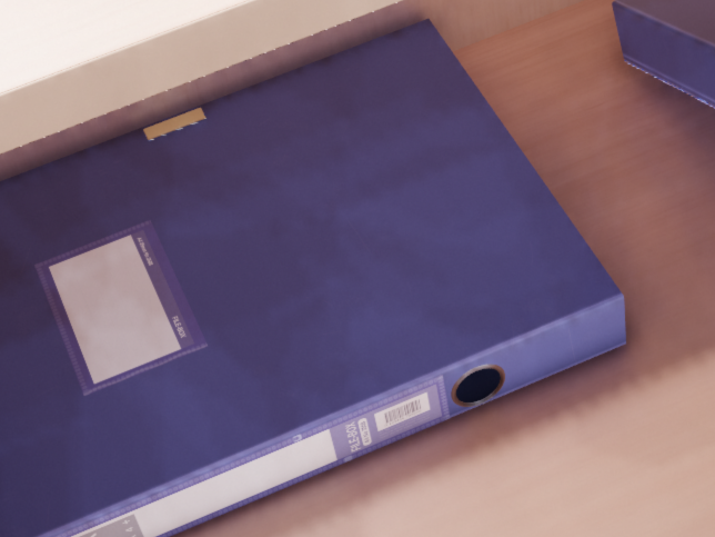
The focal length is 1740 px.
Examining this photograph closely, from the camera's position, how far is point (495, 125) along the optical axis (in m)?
0.920

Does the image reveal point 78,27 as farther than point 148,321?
No

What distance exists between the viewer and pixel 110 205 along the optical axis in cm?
92.2

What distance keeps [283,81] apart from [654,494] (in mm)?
321

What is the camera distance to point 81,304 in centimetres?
87.8

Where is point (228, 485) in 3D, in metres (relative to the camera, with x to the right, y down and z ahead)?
(-0.060, 0.101, 0.812)

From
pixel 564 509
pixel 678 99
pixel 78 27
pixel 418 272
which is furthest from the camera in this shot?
pixel 678 99

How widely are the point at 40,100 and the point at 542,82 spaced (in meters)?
0.598

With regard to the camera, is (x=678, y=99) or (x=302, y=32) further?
(x=678, y=99)

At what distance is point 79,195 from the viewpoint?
0.931 metres

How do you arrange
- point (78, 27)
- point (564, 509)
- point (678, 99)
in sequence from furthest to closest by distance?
1. point (678, 99)
2. point (564, 509)
3. point (78, 27)

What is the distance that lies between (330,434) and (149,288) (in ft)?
0.429

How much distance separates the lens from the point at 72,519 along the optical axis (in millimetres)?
791

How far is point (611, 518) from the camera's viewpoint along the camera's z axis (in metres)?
0.795

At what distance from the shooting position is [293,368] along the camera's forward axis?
0.831 m

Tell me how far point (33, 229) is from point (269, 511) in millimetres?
210

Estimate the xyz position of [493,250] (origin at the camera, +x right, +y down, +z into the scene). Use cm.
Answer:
(6.8, -0.9, 86.2)

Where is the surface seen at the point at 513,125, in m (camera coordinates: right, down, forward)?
(0.087, -0.080, 0.971)

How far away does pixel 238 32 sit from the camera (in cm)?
43.4

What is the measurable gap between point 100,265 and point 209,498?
0.150 metres

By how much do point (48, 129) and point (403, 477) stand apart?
0.428 metres

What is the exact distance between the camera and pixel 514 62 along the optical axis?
1.004 meters
